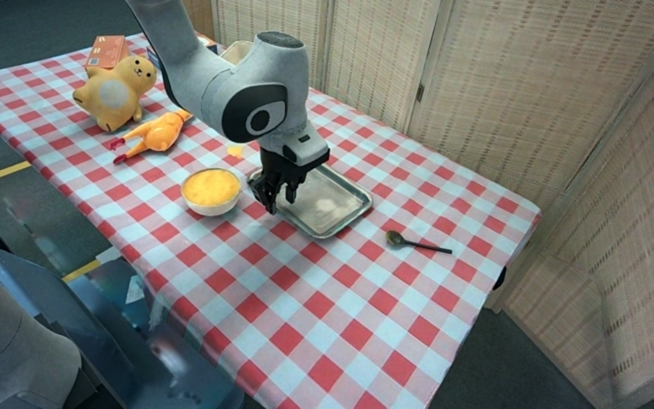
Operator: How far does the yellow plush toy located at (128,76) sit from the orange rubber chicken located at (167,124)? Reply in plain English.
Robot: The distance separating the orange rubber chicken located at (167,124) and the yellow plush toy located at (128,76) is roughly 16.1 cm.
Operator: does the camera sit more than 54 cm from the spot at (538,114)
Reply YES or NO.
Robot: YES
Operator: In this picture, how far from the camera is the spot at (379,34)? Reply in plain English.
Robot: The spot at (379,34) sits 107.4 cm from the camera.
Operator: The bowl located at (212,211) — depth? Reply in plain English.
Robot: In camera coordinates, the bowl located at (212,211) has a depth of 74.4 cm.
